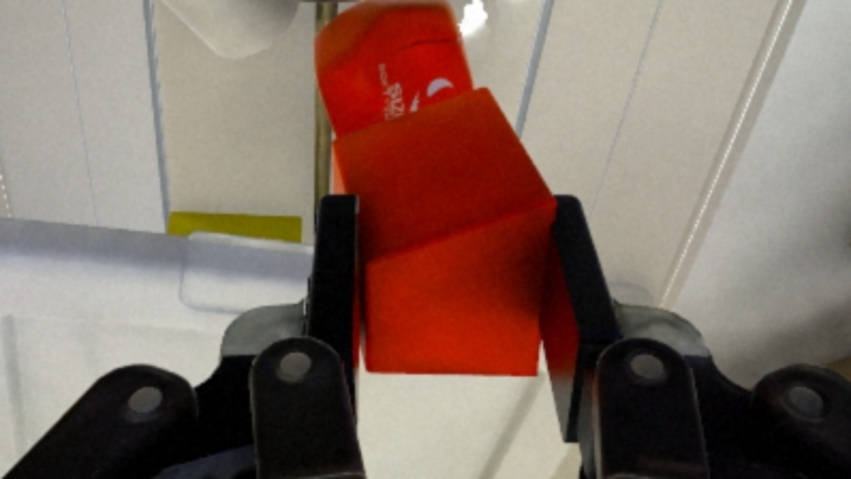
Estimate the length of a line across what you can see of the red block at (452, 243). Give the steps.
Physical span ≈ 5.1 cm
Edges: (429, 104), (474, 375)
Span in pixels = √((474 − 429)² + (375 − 104)²) = 275 px
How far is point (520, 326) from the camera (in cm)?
15.8
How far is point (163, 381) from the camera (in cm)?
11.4
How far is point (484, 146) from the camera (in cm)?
16.1
